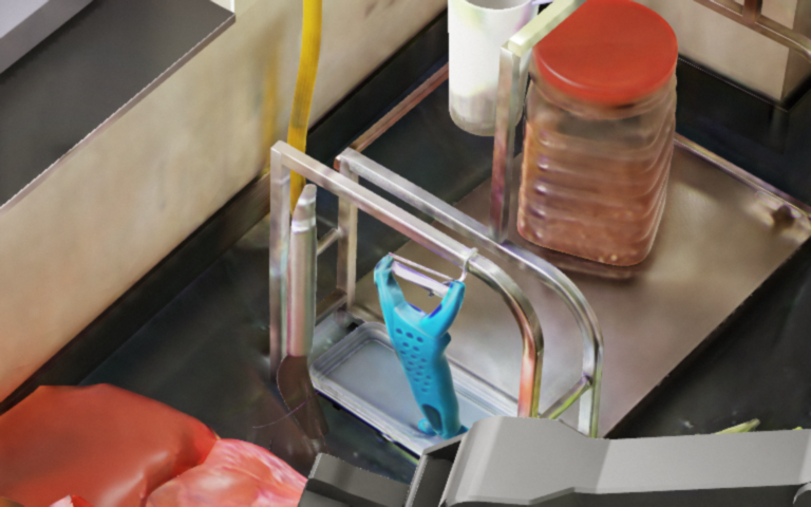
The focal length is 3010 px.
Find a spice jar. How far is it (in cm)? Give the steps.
Location: (623, 187)
Endpoints: (522, 162), (669, 171)
Size in pixels = sqrt((669 - 522)^2 + (171 - 162)^2) = 147 px
True size: about 10.8 cm
Distance from the camera = focal length * true size / size in pixels = 3010 * 10.8 / 147 = 221.1 cm
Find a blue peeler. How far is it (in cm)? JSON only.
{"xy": [427, 344], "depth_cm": 187.5}
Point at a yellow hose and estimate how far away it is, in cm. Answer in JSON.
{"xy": [305, 70], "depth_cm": 205.5}
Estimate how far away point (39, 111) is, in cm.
196.6
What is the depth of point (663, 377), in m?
2.082
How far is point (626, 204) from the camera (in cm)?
211.2
